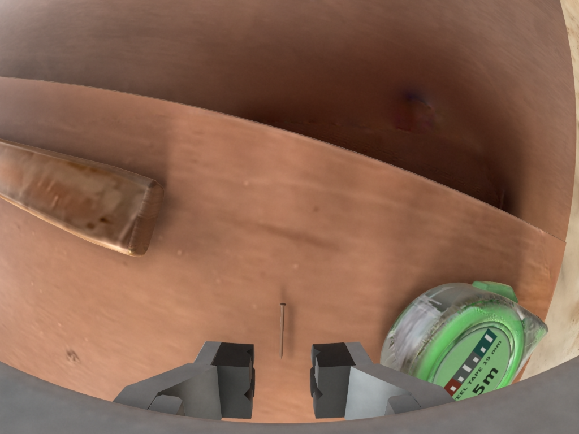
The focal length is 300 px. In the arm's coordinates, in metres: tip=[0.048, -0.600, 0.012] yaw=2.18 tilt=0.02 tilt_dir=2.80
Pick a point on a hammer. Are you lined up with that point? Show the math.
Hammer: pixel (83, 204)
Going straight down, the gripper lands at: (280, 331)
Offset right in the picture: about -0.072 m
Offset up in the picture: about 0.048 m
Picture right, in the arm's axes = (cos(yaw), sin(yaw)) = (cos(2.18), sin(2.18)) = (-0.572, 0.820)
Picture up, in the arm's axes = (-sin(yaw), cos(yaw)) = (-0.820, -0.572)
Move = offset right * picture right + offset up * picture up = -0.072 * (-0.572, 0.820) + 0.048 * (-0.820, -0.572) = (0.002, -0.086) m
Goal = tip + move = (0.048, -0.600) + (0.002, -0.086) = (0.050, -0.686) m
Distance to move = sqrt(0.002^2 + (-0.086)^2) = 0.086 m
Lined up (within 0.02 m)? 0.086 >= 0.02, so no
